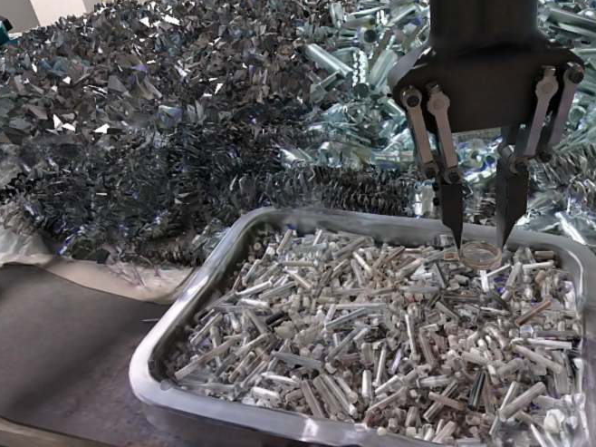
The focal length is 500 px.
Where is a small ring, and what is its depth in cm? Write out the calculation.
Location: (478, 245)
Edges: (461, 254), (501, 256)
Span in the image = sqrt((501 - 461)^2 + (256 - 254)^2) = 40 px
Actual span ≈ 2.3 cm
Depth = focal length * actual span / span in the image = 500 * 2.3 / 40 = 28.8 cm
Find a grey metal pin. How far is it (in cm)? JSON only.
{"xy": [186, 369], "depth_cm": 28.1}
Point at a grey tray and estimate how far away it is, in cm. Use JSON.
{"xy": [173, 398], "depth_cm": 26.6}
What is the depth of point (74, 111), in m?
0.485
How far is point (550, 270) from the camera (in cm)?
32.4
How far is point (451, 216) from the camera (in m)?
0.282
